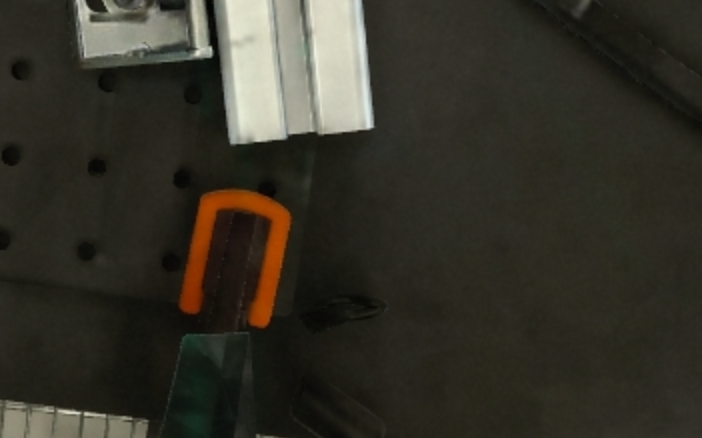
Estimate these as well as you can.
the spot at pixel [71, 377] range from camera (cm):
43
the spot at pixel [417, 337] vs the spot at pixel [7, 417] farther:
spot at pixel [7, 417]
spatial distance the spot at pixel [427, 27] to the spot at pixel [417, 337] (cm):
10
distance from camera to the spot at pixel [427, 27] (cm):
43
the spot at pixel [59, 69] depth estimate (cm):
41
